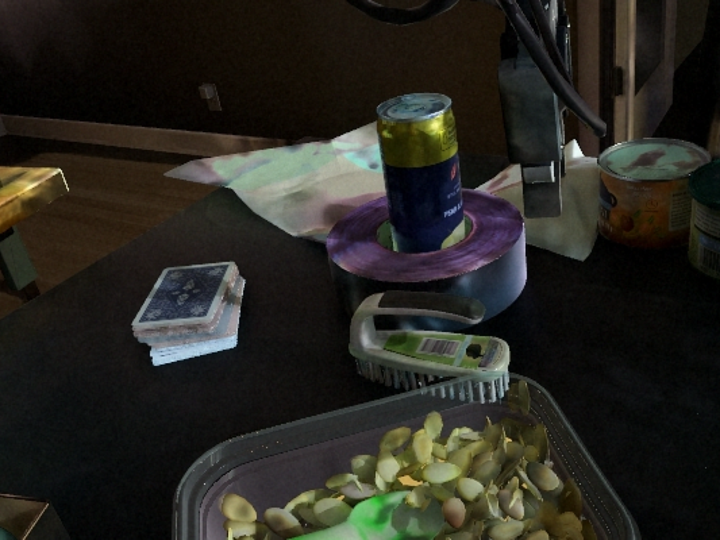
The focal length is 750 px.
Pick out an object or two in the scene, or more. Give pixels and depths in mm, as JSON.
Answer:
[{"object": "tin", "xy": [653, 223], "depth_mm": 582}]

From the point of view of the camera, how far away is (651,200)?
1.878 ft

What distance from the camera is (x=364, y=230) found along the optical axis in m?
0.598

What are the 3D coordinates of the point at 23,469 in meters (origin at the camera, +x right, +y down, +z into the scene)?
(-0.214, 0.127, 0.483)

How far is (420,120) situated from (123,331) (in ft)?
0.965

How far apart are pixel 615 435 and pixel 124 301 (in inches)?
16.56

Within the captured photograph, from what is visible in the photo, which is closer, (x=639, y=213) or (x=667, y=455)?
(x=667, y=455)

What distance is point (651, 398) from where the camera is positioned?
44.9 cm

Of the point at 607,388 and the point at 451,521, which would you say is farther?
the point at 607,388

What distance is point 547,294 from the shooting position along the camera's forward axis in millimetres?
563

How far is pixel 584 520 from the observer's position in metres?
0.319

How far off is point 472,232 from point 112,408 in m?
0.288

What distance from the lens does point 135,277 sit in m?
0.689

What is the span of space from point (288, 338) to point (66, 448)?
0.551 feet

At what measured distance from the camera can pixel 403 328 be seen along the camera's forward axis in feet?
1.777

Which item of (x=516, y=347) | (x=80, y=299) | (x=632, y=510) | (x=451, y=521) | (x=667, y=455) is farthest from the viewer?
(x=80, y=299)

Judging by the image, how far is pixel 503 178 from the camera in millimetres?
741

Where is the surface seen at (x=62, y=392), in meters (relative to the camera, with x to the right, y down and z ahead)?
(-0.216, 0.089, 0.550)
